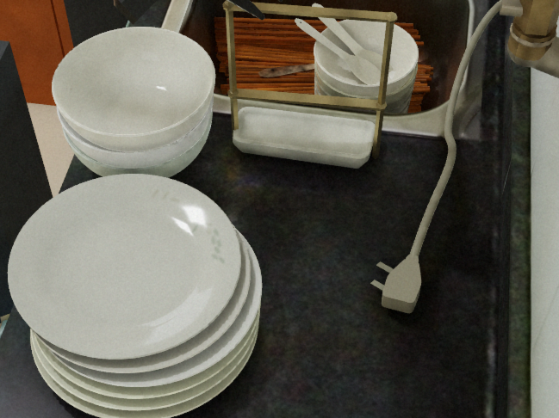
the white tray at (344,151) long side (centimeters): 14.0
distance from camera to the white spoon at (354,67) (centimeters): 109.7
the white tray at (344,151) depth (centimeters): 97.1
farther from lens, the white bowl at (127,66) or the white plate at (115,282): white bowl
